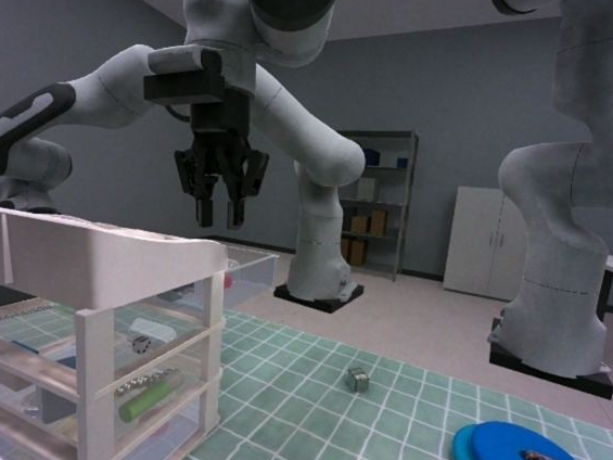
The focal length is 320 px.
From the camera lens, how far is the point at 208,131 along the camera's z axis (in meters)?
0.41

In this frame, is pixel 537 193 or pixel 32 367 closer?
pixel 32 367

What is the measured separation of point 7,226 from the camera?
241 millimetres

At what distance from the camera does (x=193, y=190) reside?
43.7 cm

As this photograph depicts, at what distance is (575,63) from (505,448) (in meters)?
0.54

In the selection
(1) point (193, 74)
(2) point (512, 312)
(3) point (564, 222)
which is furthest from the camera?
(2) point (512, 312)

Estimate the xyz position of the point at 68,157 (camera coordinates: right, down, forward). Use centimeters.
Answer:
(-54.8, -16.6, 75.1)

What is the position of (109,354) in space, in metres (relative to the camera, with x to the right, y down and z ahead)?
(-0.141, 0.089, 0.229)

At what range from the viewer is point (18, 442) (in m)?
0.25

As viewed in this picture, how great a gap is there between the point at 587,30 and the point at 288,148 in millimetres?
525

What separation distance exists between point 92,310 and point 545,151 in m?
0.67

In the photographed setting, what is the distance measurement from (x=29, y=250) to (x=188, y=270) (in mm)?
111

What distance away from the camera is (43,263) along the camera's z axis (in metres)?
0.23

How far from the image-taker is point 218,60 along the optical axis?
0.36 meters

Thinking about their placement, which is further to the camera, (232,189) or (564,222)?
(564,222)

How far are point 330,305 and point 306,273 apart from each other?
0.10 m

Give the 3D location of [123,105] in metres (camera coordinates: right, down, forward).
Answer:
(-0.367, -0.249, 0.651)

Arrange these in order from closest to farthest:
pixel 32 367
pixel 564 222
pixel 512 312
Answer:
pixel 32 367, pixel 564 222, pixel 512 312

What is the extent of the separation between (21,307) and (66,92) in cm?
45.2

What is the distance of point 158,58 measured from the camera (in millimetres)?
339

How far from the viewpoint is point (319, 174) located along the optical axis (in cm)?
70.8

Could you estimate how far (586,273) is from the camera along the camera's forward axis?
1.618ft

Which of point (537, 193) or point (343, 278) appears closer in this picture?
point (537, 193)
